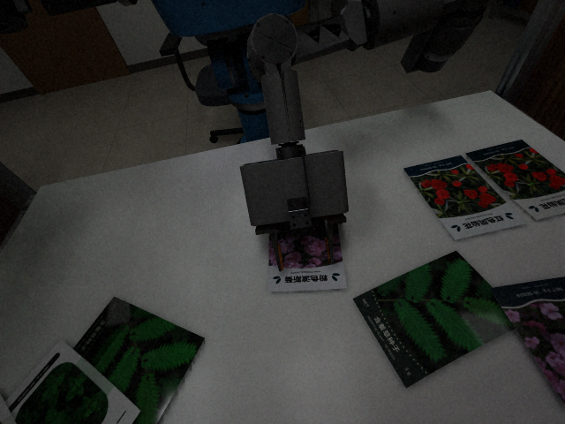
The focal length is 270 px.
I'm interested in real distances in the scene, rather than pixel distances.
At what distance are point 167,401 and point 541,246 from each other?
1.797 feet

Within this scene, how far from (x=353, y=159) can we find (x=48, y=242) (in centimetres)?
62.6

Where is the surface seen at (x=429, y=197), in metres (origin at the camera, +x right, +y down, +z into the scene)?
(0.255, -0.025, 0.473)

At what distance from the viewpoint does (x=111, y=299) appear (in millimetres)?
426

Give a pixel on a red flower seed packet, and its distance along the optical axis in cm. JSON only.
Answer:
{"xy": [533, 181], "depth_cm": 46.4}

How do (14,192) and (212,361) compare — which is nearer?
(212,361)

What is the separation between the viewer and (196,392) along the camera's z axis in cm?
33.4

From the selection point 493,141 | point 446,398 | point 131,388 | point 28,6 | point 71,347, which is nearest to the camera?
point 446,398

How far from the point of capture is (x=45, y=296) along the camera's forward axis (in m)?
0.451

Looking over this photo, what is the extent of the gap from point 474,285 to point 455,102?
48.0 cm

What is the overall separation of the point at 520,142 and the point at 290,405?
2.007 feet

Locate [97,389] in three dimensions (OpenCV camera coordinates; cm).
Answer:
(-23.2, 22.3, 34.2)

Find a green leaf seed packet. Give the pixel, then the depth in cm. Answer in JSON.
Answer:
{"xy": [139, 353], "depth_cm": 36.8}

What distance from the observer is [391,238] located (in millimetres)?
435

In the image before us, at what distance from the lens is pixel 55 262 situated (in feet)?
1.622

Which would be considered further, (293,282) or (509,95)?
(509,95)

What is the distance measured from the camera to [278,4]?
46.0 cm

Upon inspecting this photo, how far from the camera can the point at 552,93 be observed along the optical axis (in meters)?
0.588

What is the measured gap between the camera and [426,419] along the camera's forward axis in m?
0.290
